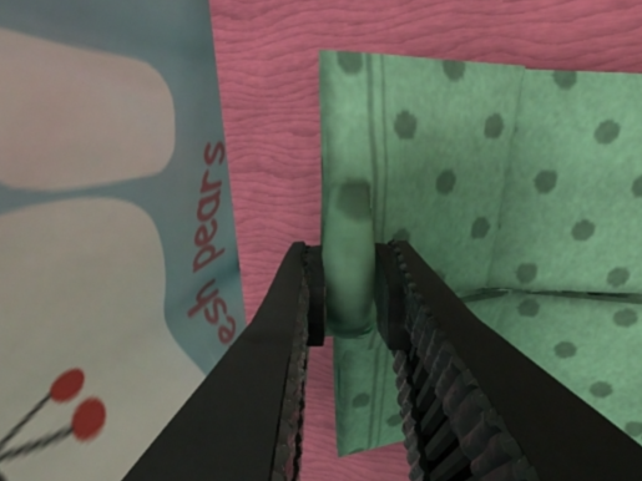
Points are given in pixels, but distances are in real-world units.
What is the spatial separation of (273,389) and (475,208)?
105mm

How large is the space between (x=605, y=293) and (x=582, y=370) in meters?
0.036

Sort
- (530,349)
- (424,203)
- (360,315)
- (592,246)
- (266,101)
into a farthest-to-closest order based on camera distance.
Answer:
(266,101) → (530,349) → (592,246) → (424,203) → (360,315)

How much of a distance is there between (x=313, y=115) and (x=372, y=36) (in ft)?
0.144

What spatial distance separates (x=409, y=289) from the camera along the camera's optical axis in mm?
73

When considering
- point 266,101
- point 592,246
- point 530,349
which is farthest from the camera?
point 266,101

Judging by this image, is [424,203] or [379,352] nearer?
[424,203]

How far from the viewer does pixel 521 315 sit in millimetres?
154

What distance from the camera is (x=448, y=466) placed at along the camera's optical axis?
65 millimetres

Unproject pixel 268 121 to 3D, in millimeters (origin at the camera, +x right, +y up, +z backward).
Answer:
(-28, 63, -183)

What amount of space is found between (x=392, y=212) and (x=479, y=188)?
4.0 centimetres

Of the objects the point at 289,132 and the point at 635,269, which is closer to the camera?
the point at 635,269

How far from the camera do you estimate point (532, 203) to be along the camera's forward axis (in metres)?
0.133

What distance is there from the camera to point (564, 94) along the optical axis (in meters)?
0.122

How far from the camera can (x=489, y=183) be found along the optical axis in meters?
0.127

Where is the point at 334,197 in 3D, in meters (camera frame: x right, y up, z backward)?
(0.003, 0.011, -0.089)

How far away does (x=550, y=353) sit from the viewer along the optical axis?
158 millimetres

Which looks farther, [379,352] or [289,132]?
[289,132]

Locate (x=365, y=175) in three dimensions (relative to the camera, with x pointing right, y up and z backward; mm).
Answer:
(12, 18, -95)

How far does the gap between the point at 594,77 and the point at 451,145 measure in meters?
0.057

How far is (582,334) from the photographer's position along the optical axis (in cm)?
15.3

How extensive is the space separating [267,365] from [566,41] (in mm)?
167

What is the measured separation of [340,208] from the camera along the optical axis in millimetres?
86
